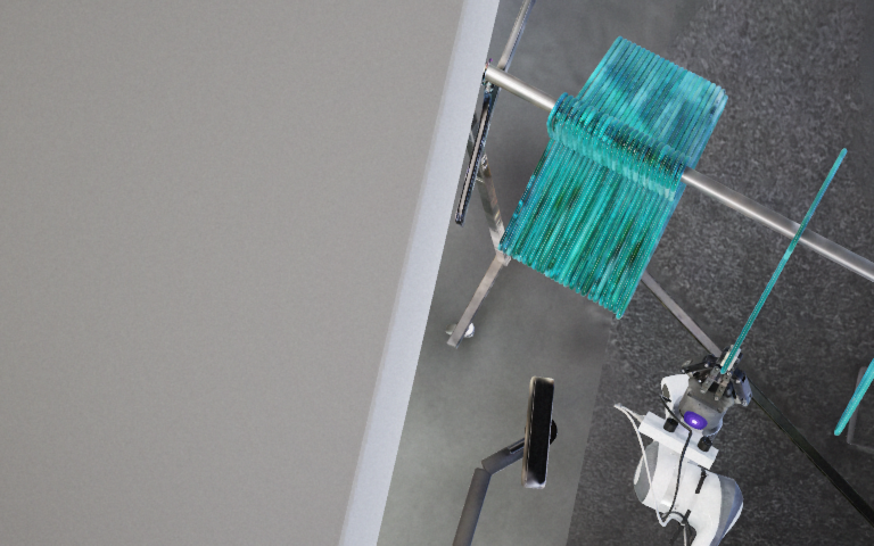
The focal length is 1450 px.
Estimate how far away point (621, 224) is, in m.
2.33
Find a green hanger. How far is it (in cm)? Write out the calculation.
Pixel: (748, 325)
Edge pixels: (721, 374), (845, 149)
Size in the image = sqrt((845 - 721)^2 + (374 - 149)^2) = 257 px
True size: about 41.7 cm
Depth = focal length * true size / size in the image = 1450 * 41.7 / 257 = 235.3 cm
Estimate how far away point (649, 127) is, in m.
2.35
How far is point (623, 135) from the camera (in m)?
2.21
